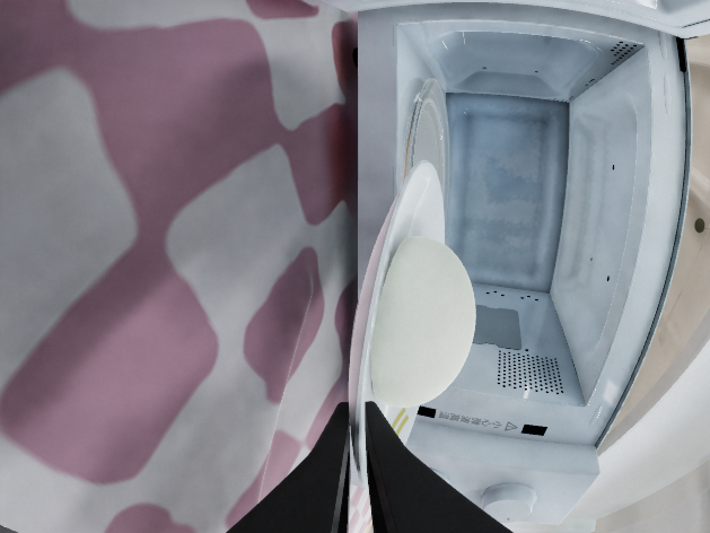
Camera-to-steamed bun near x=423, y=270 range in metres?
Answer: Approx. 0.128m.
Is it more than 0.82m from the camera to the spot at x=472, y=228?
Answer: No.
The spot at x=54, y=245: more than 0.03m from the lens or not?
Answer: Yes.
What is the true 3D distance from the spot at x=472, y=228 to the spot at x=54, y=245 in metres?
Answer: Approx. 0.474m.
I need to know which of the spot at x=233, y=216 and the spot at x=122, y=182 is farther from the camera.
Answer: The spot at x=233, y=216.
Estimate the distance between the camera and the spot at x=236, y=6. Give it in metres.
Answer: Approx. 0.111m.
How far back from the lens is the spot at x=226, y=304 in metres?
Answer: Approx. 0.145m.
